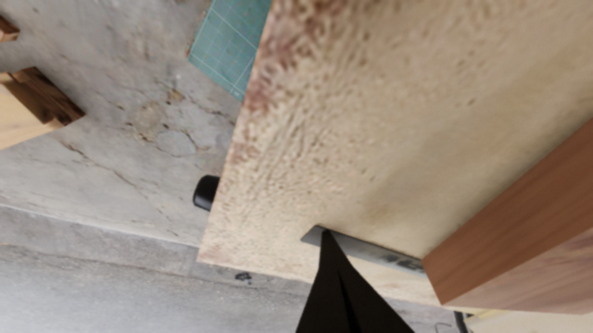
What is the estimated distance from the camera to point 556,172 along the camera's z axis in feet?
0.274

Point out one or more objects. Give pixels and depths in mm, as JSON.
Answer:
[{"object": "grey metal ruler", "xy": [381, 253], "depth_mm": 145}]

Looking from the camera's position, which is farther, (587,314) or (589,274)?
(587,314)

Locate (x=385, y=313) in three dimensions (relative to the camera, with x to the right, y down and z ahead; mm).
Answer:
(30, 50, 68)

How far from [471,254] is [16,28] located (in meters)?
0.689

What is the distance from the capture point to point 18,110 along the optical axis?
360mm

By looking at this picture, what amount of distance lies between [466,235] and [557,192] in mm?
46

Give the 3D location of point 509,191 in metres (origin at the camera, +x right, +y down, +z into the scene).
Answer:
(0.106, 0.013, 0.099)

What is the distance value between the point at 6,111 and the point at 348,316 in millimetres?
636

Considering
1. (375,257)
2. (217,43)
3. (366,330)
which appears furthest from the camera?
(217,43)

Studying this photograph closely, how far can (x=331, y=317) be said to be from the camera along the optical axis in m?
0.066

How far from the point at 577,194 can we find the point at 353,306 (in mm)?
97

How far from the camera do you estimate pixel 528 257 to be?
89 mm

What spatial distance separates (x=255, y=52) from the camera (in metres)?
0.356

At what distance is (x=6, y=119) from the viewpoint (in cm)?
37.2

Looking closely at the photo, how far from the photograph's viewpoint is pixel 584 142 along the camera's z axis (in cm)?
7.7

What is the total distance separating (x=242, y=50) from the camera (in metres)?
0.354

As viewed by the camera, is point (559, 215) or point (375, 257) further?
point (375, 257)
